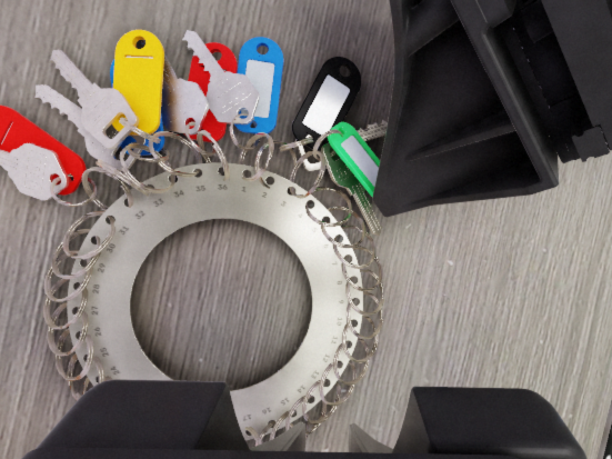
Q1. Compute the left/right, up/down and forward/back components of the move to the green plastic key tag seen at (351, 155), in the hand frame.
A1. Should be 1.1 cm right, 10.6 cm up and 6.7 cm forward.

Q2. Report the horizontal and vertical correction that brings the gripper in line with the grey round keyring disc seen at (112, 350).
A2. Move 10.3 cm left and 2.1 cm up.

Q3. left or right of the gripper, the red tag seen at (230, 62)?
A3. For the red tag seen at (230, 62), it's left.

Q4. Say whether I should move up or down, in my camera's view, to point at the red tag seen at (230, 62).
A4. Camera frame says up.

